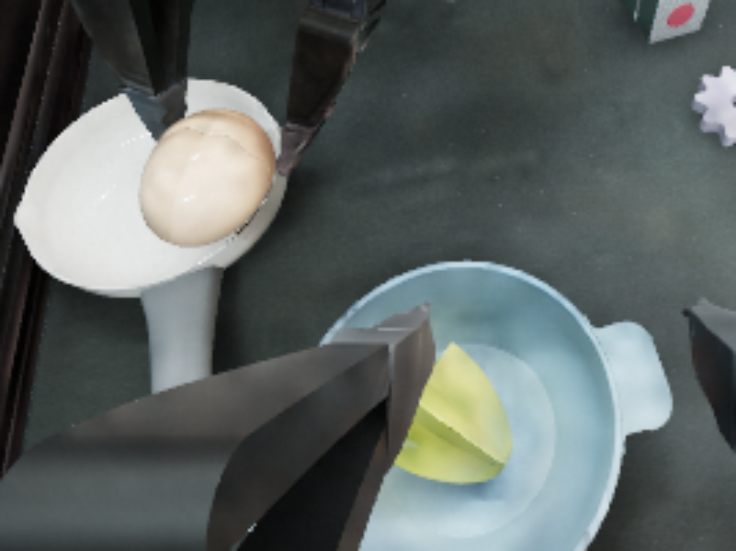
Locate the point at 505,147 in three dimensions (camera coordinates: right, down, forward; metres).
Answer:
(0.079, -0.073, 0.305)

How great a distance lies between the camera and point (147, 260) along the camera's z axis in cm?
33.1

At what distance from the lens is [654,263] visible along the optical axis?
0.260m

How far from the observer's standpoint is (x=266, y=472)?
2.81 inches

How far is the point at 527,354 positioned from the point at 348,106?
0.593 feet

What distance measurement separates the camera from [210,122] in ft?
0.762

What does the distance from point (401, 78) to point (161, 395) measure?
293 mm

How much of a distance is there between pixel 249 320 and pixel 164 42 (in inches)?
5.18

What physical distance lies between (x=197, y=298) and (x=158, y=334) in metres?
0.019

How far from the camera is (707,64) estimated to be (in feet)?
0.948

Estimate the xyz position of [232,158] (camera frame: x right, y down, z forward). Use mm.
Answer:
(-44, -46, 228)

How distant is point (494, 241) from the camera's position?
28.8 cm

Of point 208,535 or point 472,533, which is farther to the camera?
point 472,533

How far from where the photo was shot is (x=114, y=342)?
0.322 meters

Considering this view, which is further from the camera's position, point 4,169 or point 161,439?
point 4,169

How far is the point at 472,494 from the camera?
9.80 inches

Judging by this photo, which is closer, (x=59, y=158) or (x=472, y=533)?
(x=472, y=533)

